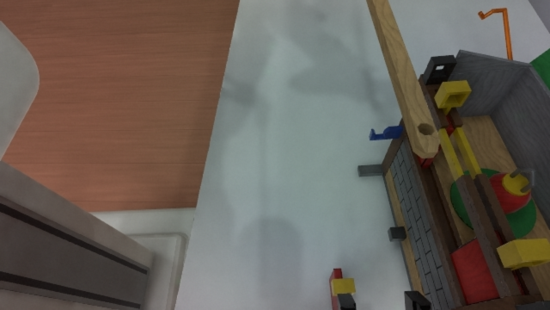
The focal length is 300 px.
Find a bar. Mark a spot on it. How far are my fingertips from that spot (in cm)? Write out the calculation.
Where the fingertips would meet: at (379, 307), depth ~ 18.1 cm
Bar: at (405, 74), depth ~ 15.0 cm
Ahead = object depth - fingertip depth = 15.0 - 18.1 = -3.1 cm
Right of the fingertips ~ 0.2 cm
Down from the fingertips ~ -13.1 cm
Straight-line distance = sqrt(ahead**2 + right**2 + down**2) = sqrt((-3.1)**2 + 0.2**2 + (-13.1)**2) = 13.5 cm
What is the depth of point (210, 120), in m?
1.471
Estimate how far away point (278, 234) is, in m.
0.399
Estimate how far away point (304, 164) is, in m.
0.451
